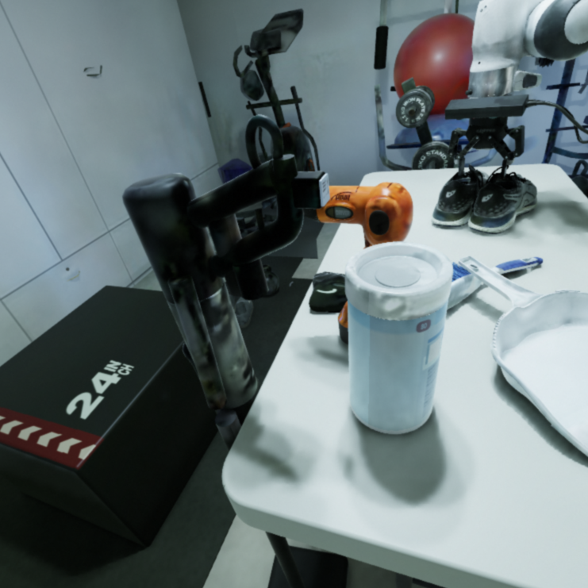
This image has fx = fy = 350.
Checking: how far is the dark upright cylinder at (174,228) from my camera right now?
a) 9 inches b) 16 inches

b) 16 inches

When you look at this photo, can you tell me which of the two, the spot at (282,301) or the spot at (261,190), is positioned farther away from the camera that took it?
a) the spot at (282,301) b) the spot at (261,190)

a) the spot at (282,301)

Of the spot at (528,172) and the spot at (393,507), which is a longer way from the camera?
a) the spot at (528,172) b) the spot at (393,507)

a) the spot at (528,172)

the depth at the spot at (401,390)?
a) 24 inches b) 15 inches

b) 15 inches

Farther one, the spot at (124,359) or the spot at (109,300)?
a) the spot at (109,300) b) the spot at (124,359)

a) the spot at (109,300)

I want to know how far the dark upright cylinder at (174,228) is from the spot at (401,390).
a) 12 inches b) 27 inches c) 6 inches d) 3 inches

a) 12 inches

